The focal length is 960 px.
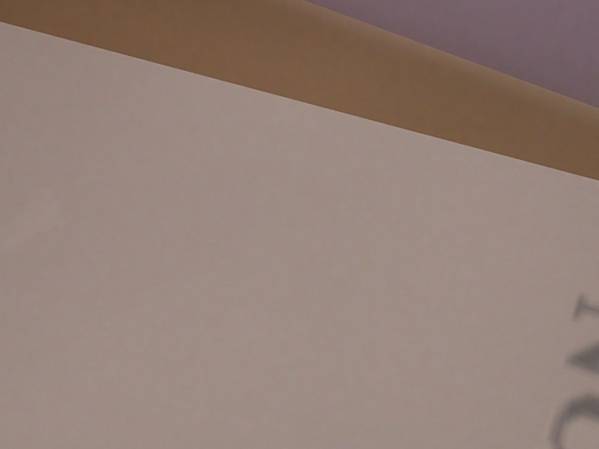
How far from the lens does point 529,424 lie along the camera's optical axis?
16.6 centimetres

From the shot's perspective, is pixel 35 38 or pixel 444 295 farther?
pixel 35 38

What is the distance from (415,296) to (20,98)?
9.9cm

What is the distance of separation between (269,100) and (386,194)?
0.038 metres

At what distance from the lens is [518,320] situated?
18.1 centimetres

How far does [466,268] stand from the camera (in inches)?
7.45

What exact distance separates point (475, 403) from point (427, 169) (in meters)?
0.058

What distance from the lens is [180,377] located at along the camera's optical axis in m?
0.167

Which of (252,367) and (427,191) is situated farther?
(427,191)

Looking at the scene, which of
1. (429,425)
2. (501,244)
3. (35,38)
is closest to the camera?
(429,425)

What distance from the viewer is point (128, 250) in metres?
0.186

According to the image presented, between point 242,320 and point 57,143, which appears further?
point 57,143

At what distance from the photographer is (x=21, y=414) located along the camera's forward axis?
159mm

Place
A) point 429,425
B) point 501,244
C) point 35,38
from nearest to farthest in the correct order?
point 429,425, point 501,244, point 35,38

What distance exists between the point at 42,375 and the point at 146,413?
0.020m

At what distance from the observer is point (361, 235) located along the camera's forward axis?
19.3cm

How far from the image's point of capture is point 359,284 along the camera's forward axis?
18.4cm

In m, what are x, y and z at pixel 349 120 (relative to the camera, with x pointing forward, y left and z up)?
(0.217, -0.011, 0.024)

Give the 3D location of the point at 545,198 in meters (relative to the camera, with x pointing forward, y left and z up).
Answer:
(0.204, -0.052, 0.006)

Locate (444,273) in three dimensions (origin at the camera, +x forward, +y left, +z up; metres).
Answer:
(0.188, -0.028, -0.010)

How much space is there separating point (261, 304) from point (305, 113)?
56 millimetres

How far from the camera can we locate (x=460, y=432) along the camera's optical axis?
0.164m

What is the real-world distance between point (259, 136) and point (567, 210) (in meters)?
0.067
